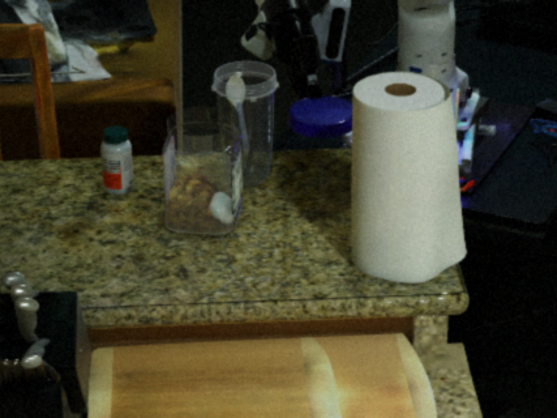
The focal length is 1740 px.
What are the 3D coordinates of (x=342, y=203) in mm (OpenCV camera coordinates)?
(104, -10, 2820)

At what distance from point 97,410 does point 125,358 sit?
136 mm

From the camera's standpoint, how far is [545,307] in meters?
4.33

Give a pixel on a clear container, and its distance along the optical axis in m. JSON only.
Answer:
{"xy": [217, 187], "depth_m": 2.685}

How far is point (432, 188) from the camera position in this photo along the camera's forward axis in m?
2.53

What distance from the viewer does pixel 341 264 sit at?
8.691ft

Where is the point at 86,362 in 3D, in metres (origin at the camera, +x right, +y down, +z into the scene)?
(-0.276, 0.221, 2.505)

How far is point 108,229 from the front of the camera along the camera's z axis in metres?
2.75

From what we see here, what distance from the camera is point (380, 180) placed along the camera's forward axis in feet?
8.30

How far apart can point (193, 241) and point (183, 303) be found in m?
0.18

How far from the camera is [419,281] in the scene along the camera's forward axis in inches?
102.28

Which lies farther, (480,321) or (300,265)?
(480,321)

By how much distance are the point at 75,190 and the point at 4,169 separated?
14.9 centimetres

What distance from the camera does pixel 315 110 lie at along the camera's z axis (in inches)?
112.47

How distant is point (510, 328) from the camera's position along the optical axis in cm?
426.9

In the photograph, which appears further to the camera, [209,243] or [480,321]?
[480,321]

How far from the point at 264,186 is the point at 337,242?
0.22m

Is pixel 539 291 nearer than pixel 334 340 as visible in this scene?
No
